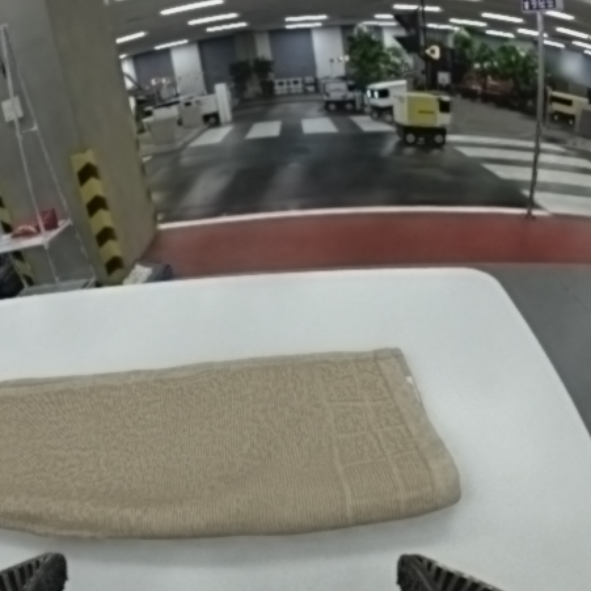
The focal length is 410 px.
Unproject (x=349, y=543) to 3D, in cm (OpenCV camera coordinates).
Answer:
(3.6, 14.5, 21.3)

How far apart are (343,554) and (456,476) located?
3.18 inches

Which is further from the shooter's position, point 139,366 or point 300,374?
point 139,366

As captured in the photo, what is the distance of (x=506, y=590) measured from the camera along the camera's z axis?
0.570 ft

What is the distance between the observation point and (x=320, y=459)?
0.248m

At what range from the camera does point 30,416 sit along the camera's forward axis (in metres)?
0.297

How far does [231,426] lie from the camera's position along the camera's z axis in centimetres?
28.2

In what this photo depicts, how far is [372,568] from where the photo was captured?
0.198m

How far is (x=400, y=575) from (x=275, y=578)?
0.137 meters

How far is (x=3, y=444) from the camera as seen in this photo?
0.269 meters

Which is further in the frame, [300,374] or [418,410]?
[300,374]

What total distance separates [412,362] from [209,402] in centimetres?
17.6

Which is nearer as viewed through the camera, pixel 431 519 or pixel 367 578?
pixel 367 578

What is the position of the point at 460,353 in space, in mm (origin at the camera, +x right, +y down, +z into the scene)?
(151, 48, 353)

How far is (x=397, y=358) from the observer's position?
0.343 metres

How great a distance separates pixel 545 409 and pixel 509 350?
7.5 centimetres

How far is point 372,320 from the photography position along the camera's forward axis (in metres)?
0.402
